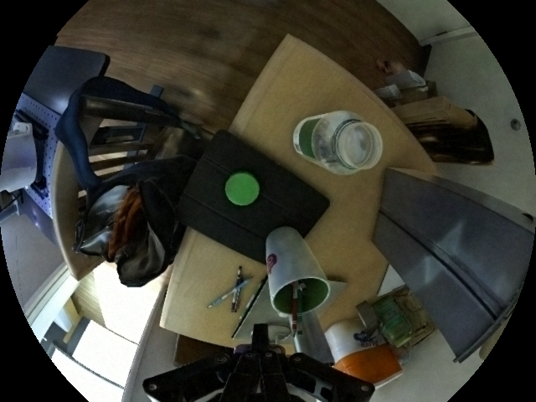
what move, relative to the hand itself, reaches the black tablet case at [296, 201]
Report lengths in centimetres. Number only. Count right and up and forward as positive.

[5.8, 12.1, 20.3]

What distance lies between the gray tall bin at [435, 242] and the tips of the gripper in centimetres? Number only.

28.6

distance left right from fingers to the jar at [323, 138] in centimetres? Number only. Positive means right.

6.5

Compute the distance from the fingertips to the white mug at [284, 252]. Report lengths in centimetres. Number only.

14.4

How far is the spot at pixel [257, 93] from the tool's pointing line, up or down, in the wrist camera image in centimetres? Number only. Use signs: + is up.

30.3

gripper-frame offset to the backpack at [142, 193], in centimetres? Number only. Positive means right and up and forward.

[-20.9, 13.2, 12.8]

